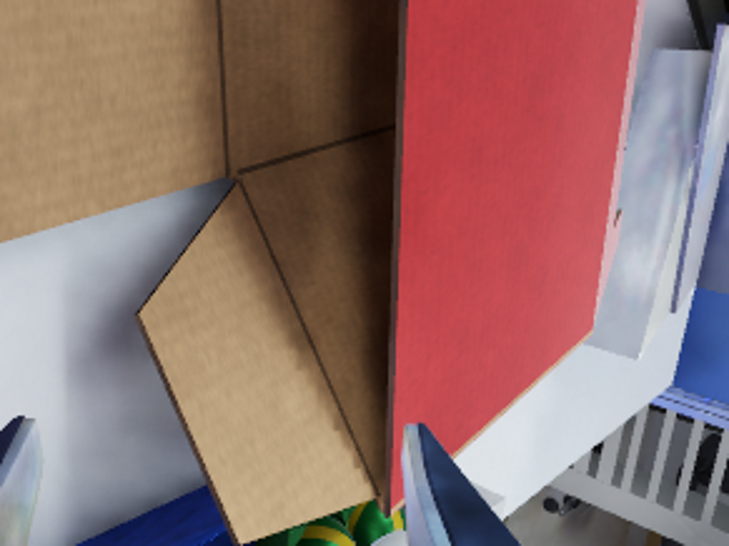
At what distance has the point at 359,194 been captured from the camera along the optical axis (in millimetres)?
281

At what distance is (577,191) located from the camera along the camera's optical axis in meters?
0.307

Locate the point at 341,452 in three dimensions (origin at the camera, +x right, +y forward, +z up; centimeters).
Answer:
(-0.8, 23.9, -5.6)

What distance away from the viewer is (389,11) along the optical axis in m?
0.287

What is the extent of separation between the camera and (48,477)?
21.3 centimetres

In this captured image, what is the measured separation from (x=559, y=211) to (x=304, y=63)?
11.3 cm

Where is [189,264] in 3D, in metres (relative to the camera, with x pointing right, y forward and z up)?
(-0.051, 0.213, 0.003)

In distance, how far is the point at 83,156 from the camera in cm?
19.3

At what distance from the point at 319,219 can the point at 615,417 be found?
0.522 metres

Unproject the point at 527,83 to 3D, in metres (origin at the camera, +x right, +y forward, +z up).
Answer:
(0.051, 0.249, 0.061)

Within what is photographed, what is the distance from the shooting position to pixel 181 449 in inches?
10.11

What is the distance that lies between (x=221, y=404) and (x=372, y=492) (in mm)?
65

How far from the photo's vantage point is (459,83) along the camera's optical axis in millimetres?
215

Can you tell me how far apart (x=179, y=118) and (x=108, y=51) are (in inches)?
1.21

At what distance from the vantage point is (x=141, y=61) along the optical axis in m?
0.201

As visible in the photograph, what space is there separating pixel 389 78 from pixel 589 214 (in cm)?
10.1

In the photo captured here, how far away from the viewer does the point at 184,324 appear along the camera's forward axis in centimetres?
20.5
